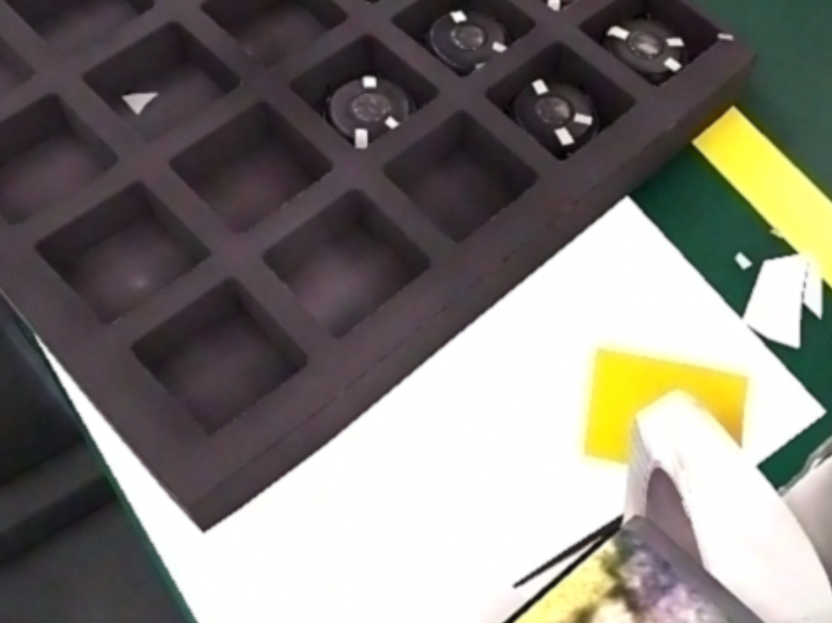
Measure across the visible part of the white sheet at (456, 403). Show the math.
Actual size ≈ 30.3 cm
Opposite edges: (167, 568), (693, 269)
Size in pixels = √((693 - 167)² + (568 - 269)²) = 605 px
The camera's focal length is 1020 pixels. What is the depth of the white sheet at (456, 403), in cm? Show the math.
Depth = focal length × actual size / size in pixels = 1020 × 30.3 / 605 = 51.1 cm
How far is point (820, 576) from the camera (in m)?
0.36
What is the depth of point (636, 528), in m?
0.37
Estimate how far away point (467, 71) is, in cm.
58.6
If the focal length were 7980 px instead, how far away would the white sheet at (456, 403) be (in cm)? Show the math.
Depth = focal length × actual size / size in pixels = 7980 × 30.3 / 605 = 399.7 cm
